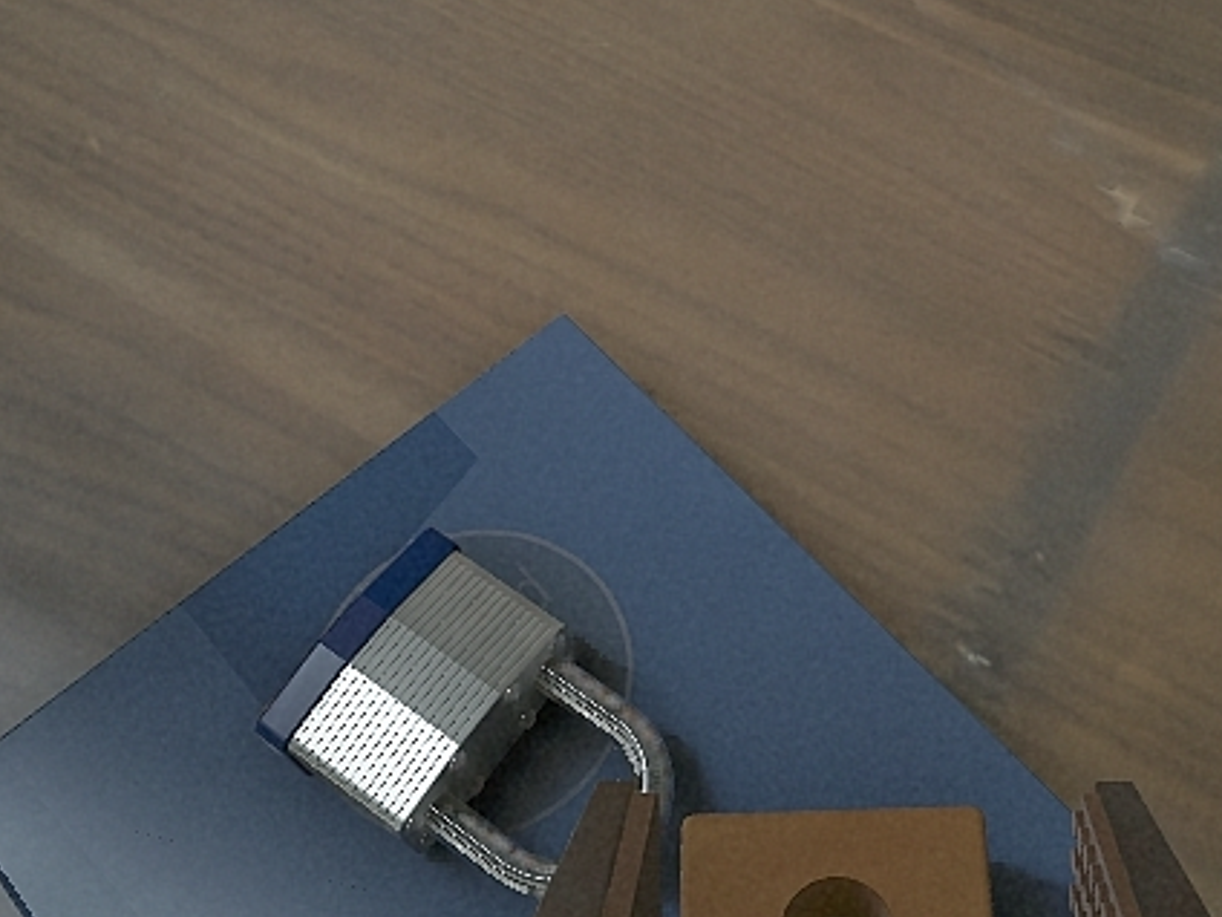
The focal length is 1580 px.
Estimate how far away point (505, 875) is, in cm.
29.0
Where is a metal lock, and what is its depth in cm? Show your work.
Location: (419, 644)
Edges: (407, 844), (567, 633)
Apparent span = √((567 - 407)² + (844 - 633)²) = 265 px
True span ≈ 4.8 cm
Distance from the camera = focal length × true span / apparent span = 1580 × 4.8 / 265 = 28.6 cm
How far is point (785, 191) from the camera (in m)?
0.417
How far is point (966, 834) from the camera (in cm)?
27.2
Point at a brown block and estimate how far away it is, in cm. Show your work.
Location: (912, 915)
Edges: (680, 898), (991, 898)
Apparent span = 991 - 680 = 311 px
True span ≈ 5.3 cm
Distance from the camera = focal length × true span / apparent span = 1580 × 5.3 / 311 = 26.9 cm
